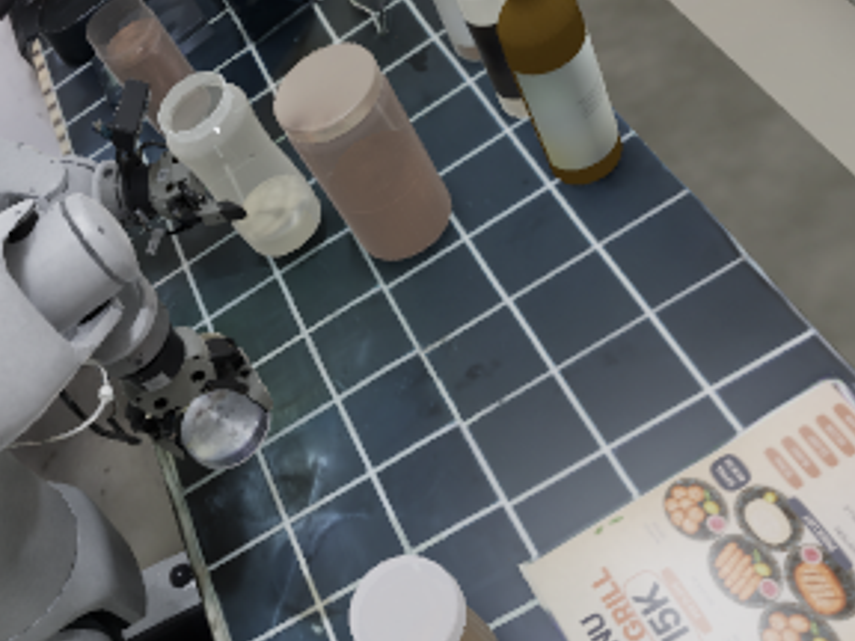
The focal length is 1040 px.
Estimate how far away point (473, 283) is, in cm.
106.2
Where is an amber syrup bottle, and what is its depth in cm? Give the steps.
Position in the image: (577, 84)
Endpoints: (515, 83), (594, 56)
Size in the image = sqrt((594 - 515)^2 + (83 - 56)^2) = 83 px
True size ≈ 7.2 cm
Distance = focal length * true size / size in the image = 1040 * 7.2 / 83 = 90.2 cm
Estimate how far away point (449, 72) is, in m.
1.212
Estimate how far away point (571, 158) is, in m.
1.018
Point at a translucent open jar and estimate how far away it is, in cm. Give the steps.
Position in the image: (256, 170)
Endpoints: (177, 86), (305, 242)
Size in the image = sqrt((305 - 177)^2 + (242 - 86)^2) = 202 px
True size ≈ 21.5 cm
Distance = focal length * true size / size in the image = 1040 * 21.5 / 202 = 110.7 cm
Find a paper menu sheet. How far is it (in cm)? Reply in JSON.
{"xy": [693, 609], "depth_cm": 82.0}
